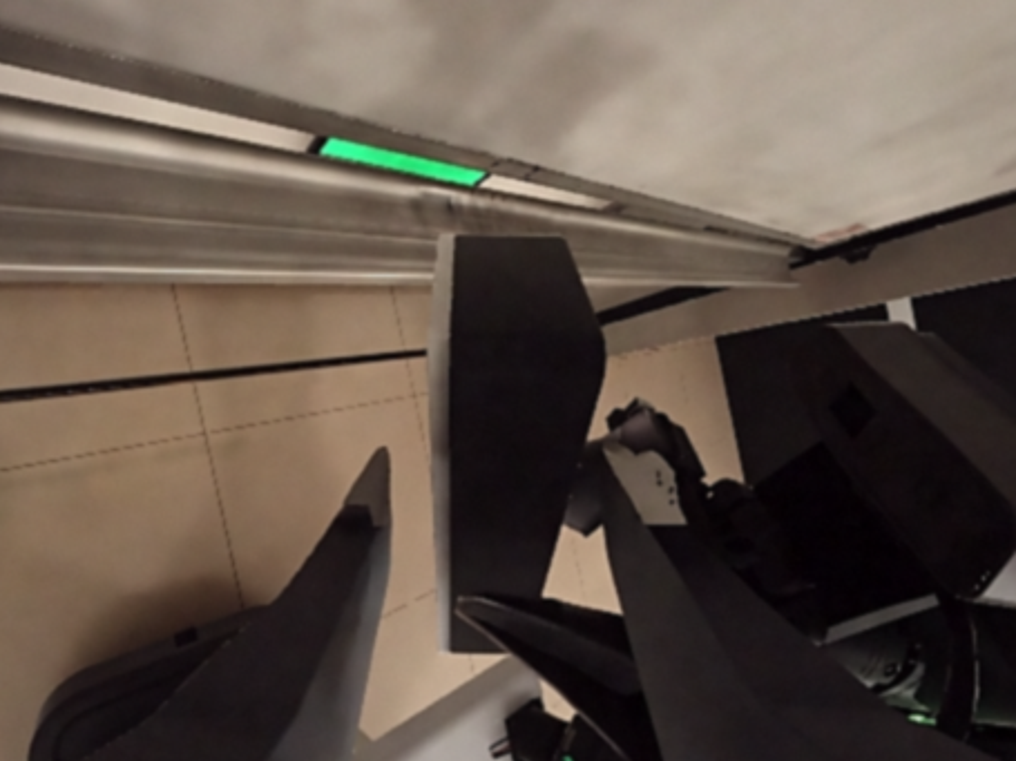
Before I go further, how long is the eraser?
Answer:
8.7 cm.
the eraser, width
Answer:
2.8 cm.
